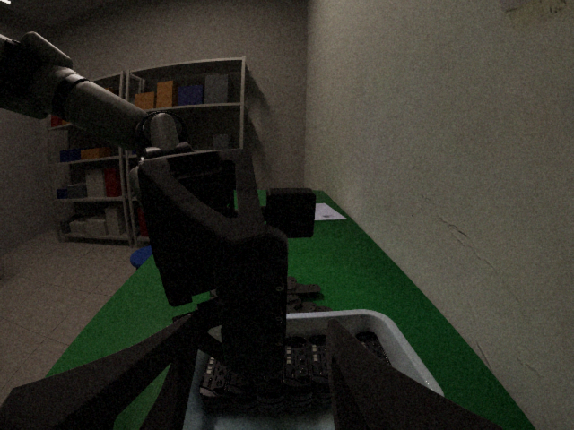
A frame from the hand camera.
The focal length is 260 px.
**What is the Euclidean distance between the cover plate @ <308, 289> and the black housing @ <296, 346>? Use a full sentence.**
The vector from the cover plate @ <308, 289> to the black housing @ <296, 346> has a length of 20.2 centimetres.

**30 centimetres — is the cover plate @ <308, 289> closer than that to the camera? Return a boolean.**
False

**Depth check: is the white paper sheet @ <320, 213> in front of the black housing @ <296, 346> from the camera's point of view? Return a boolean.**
False

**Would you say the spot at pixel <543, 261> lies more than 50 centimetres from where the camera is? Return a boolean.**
False

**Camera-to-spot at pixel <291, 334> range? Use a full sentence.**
The distance between the camera and the spot at pixel <291, 334> comes out to 33.9 centimetres.

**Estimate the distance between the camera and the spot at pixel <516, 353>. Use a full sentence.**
The range from the camera to the spot at pixel <516, 353> is 23.0 centimetres.

